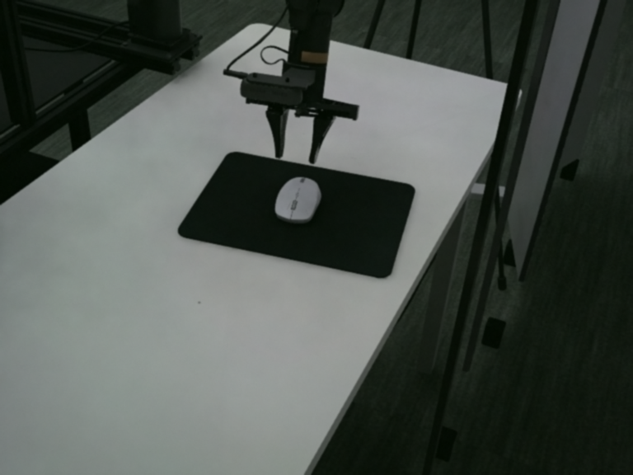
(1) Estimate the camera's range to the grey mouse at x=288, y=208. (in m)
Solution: 1.19 m.
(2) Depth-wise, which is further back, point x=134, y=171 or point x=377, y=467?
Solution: Point x=377, y=467.
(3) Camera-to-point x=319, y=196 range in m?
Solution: 1.23 m.
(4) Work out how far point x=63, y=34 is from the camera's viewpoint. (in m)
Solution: 1.57 m.
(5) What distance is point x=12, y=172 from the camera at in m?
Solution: 1.65 m.
